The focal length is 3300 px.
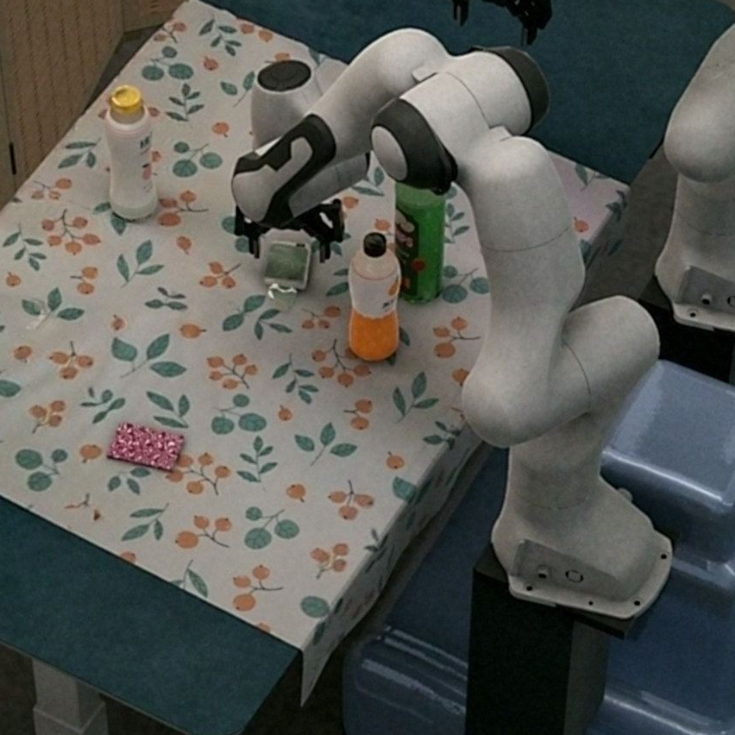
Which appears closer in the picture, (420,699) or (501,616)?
(501,616)

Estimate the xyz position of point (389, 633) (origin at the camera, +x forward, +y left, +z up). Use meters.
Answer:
(4.522, -0.030, -0.364)

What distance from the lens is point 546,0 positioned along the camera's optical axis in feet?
13.740

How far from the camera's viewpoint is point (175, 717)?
3953mm

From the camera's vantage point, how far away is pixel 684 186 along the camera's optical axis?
4231mm

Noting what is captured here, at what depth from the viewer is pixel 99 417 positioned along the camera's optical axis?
4.248m

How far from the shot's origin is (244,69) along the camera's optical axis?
15.274 feet

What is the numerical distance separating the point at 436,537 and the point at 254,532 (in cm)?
56.7

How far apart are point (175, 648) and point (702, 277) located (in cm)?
86.2

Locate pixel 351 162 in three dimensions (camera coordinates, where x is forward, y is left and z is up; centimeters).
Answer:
(409.6, 2.0, 25.4)

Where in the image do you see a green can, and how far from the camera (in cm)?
[424,241], 428.3 cm

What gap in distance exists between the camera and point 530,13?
4220 mm

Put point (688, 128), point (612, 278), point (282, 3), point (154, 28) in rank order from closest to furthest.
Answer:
1. point (688, 128)
2. point (282, 3)
3. point (612, 278)
4. point (154, 28)

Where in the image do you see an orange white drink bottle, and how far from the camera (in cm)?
(376,310), 423.0 cm

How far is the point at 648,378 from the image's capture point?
4.285 meters

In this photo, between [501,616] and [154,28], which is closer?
[501,616]

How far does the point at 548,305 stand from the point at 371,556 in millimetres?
517

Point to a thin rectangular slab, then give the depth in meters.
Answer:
(162, 446), 4.209 meters

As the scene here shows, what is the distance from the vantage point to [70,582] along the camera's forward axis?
408.0cm

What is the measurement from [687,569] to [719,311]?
1.157ft
